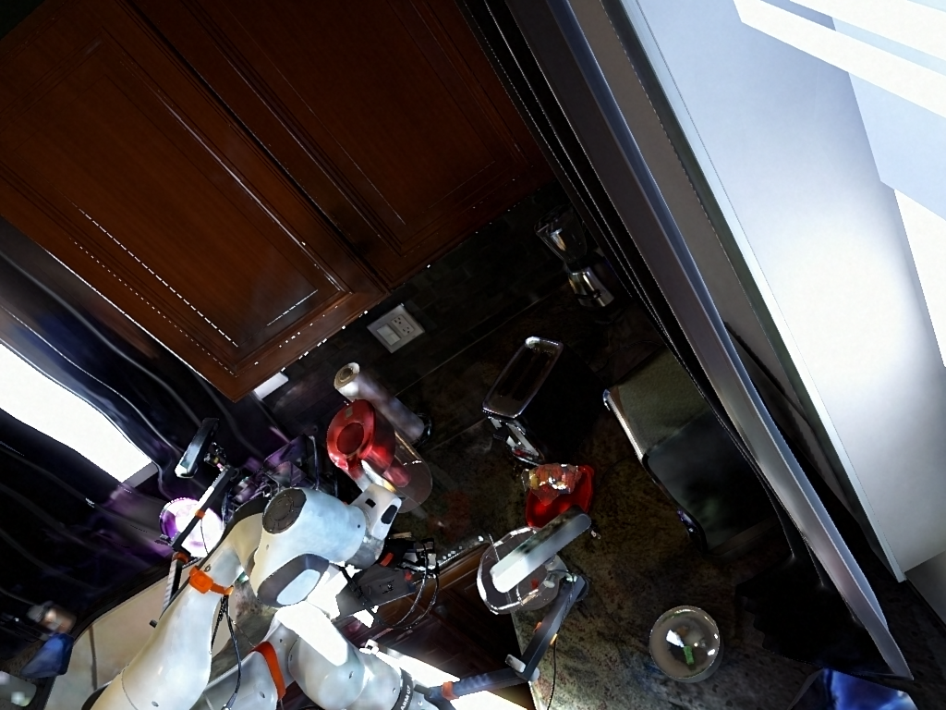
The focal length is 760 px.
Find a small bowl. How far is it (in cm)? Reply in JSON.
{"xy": [709, 652], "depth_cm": 127.0}
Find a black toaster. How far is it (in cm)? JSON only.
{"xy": [559, 398], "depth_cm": 166.8}
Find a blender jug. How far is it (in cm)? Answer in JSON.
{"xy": [567, 226], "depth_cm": 181.0}
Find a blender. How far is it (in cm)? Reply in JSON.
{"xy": [597, 294], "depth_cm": 192.4}
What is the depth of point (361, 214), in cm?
147.2
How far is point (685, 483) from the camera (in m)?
1.220
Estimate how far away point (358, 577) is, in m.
1.149
